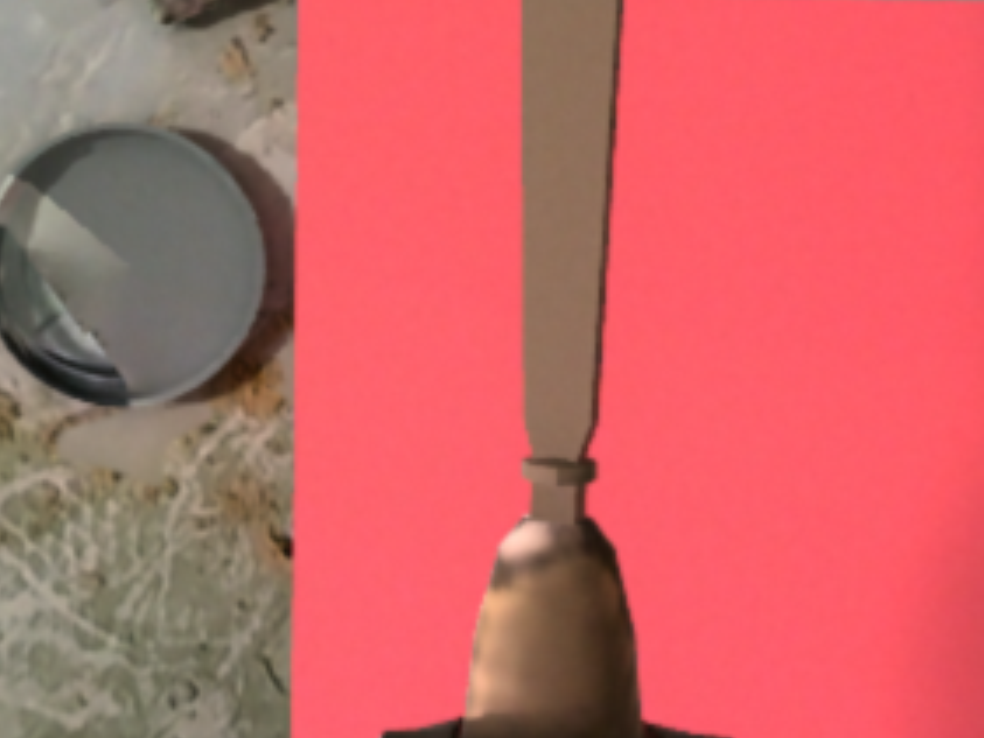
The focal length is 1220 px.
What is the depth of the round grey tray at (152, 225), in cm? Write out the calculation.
True size ~ 17.6 cm
Edges: (122, 122), (122, 405)
Apparent size = 405 - 122 = 283 px
Distance = focal length * true size / apparent size = 1220 * 17.6 / 283 = 75.9 cm
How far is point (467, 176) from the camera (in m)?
0.307
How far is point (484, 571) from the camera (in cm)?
31.3
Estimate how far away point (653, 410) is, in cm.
31.1
